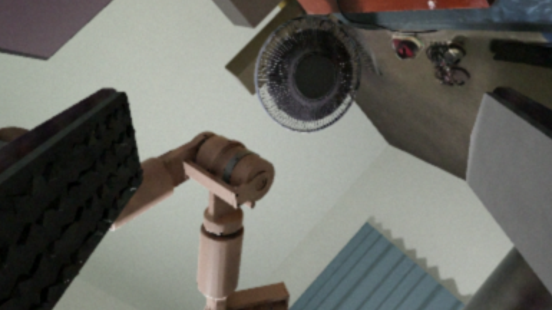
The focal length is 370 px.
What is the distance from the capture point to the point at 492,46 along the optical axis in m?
1.509

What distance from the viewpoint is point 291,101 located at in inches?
44.83

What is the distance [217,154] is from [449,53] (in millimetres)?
1608

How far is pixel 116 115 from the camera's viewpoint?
8.1cm

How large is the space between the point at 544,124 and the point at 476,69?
195.5 centimetres

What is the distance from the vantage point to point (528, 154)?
2.61 inches

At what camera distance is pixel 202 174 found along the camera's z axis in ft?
1.802

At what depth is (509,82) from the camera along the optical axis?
63.77 inches

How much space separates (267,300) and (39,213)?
71.6 cm

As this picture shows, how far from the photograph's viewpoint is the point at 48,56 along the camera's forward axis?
636 millimetres

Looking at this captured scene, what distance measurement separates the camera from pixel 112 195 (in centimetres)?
8.3

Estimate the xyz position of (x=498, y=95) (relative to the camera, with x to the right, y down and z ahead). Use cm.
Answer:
(5.0, -1.4, 8.0)

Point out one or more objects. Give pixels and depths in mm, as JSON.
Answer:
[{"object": "black fan", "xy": [310, 72], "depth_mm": 1121}]

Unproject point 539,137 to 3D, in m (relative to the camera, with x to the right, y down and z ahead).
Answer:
(0.047, -0.003, 0.063)
